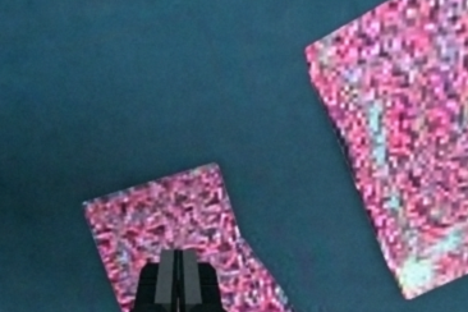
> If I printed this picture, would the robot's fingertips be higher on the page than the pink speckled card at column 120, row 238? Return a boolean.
False.
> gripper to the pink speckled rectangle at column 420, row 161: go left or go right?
Right.
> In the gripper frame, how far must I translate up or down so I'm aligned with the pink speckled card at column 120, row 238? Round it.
Down: 3 cm.
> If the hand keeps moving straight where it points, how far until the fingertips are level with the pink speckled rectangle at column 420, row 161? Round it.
10 cm.
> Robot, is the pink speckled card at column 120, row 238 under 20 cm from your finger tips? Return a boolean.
True
